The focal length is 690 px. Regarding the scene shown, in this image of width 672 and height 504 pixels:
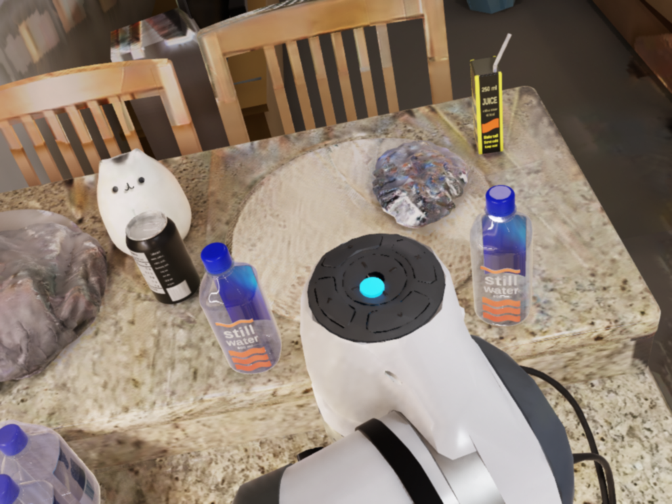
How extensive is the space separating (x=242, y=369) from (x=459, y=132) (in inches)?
20.93

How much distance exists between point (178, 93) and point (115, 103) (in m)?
0.13

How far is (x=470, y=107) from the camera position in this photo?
1.13 metres

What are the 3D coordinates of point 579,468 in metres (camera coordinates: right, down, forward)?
(0.278, 0.248, 0.787)

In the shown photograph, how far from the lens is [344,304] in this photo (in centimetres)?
32.8

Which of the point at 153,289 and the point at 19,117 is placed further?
the point at 19,117

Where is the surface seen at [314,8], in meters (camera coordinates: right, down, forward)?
(-0.042, -0.465, 1.316)

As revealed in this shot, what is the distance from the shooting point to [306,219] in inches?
39.36

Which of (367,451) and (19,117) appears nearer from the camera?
(367,451)

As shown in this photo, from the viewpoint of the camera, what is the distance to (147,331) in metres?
0.90

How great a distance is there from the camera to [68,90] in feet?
4.22

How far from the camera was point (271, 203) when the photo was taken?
1042mm

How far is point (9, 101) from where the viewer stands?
4.227 feet

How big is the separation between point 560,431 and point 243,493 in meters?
0.16

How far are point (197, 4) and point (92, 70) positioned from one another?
0.94 metres

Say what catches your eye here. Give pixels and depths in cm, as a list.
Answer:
- wooden chair (219, 46): 133.8 cm
- blue capped water bottle (236, 310): 73.1 cm

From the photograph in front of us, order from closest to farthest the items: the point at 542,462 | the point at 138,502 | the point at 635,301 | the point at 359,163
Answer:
the point at 542,462
the point at 635,301
the point at 138,502
the point at 359,163

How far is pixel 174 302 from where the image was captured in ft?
3.01
